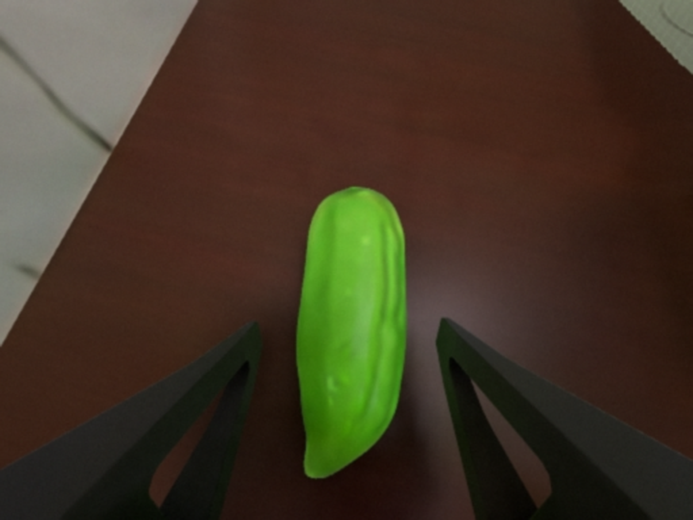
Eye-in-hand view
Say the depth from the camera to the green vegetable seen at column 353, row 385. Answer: Relative to the camera, the green vegetable seen at column 353, row 385 sits at a depth of 10.2 centimeters.
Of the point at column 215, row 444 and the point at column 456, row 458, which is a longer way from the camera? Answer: Comparing how far the point at column 215, row 444 and the point at column 456, row 458 are from the camera, the farther is the point at column 456, row 458.
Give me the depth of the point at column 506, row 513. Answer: The distance between the camera and the point at column 506, row 513 comes out to 7.6 centimeters.
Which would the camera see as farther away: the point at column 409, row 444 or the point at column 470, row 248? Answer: From the camera's viewpoint, the farther of the point at column 409, row 444 and the point at column 470, row 248 is the point at column 470, row 248.
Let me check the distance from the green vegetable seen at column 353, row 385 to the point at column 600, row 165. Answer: A straight line from the green vegetable seen at column 353, row 385 to the point at column 600, row 165 would be 20.7 centimeters long.
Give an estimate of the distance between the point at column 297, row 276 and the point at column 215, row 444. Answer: The distance from the point at column 297, row 276 to the point at column 215, row 444 is 8.8 centimeters.
